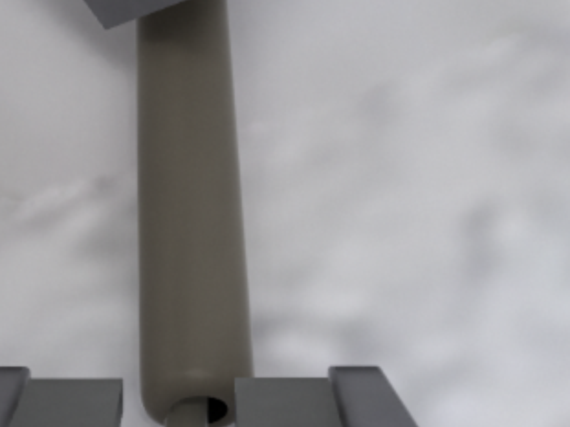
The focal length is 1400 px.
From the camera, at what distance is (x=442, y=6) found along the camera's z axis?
0.164 m

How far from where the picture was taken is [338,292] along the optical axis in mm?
138

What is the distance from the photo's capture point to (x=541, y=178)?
148 millimetres

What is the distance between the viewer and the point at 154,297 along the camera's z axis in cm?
12.6

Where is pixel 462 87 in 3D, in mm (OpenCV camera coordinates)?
(20, -14, 156)

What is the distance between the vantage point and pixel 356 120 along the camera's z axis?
152mm

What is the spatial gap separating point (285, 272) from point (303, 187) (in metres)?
0.011

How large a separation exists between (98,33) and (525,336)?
0.059 metres

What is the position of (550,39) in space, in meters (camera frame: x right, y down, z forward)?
(0.030, -0.020, 0.161)

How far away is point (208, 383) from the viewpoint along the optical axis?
0.121 m

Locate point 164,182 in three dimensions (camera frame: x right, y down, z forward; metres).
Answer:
(-0.012, -0.003, 0.133)

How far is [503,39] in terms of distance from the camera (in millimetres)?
161

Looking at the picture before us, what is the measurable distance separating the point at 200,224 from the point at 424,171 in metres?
0.029

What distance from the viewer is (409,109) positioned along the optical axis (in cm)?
15.4

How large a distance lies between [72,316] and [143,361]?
0.014 m

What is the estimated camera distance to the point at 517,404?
0.431 ft

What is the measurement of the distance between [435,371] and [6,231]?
0.045 metres

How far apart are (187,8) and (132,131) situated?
1.4cm
